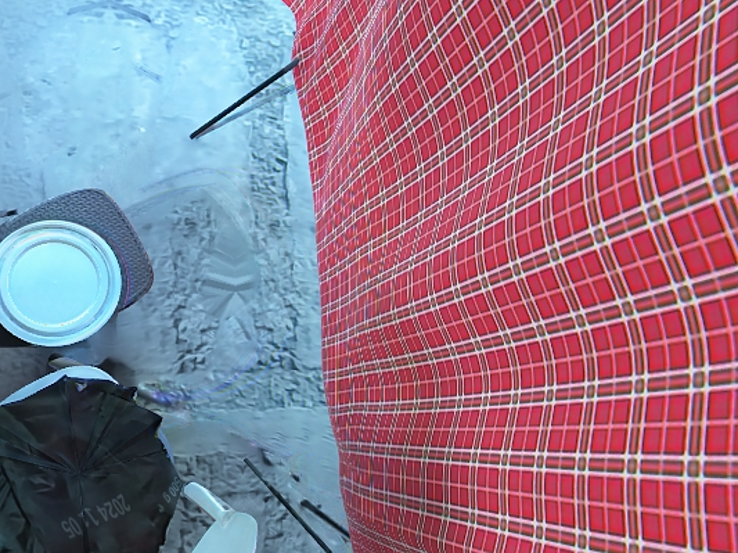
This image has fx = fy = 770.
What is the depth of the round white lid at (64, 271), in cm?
147.5
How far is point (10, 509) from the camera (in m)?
1.41
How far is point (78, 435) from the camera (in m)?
1.46
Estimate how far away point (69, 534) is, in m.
1.43
